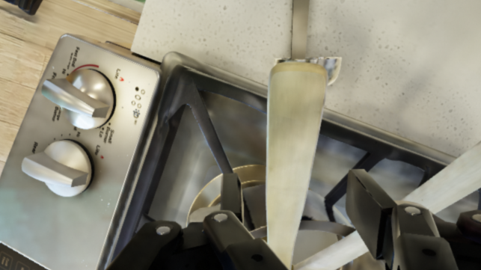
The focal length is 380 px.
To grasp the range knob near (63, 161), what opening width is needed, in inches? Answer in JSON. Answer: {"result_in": 2.1}
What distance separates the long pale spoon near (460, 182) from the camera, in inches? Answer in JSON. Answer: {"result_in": 7.2}
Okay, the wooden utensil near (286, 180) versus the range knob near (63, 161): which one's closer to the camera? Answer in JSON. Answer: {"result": "wooden utensil"}
